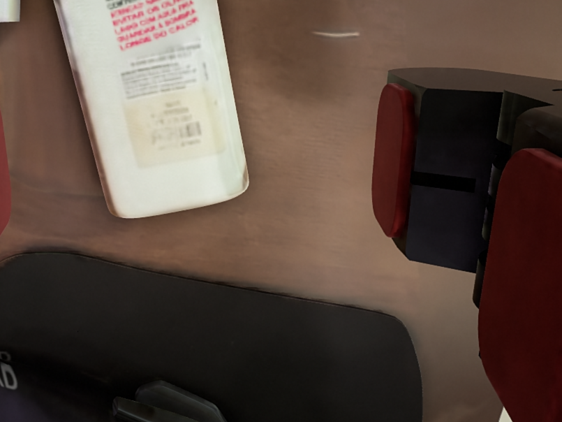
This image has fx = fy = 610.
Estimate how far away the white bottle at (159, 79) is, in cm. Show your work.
True size ≈ 4.9 cm
Endpoints: (78, 94), (228, 67)
Size in pixels = sqrt((228 - 78)^2 + (94 - 67)^2) = 152 px
Depth = focal length * true size / size in pixels = 610 * 4.9 / 152 = 19.7 cm
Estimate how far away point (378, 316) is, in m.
0.246
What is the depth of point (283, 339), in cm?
24.9
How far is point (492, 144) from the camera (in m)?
0.121
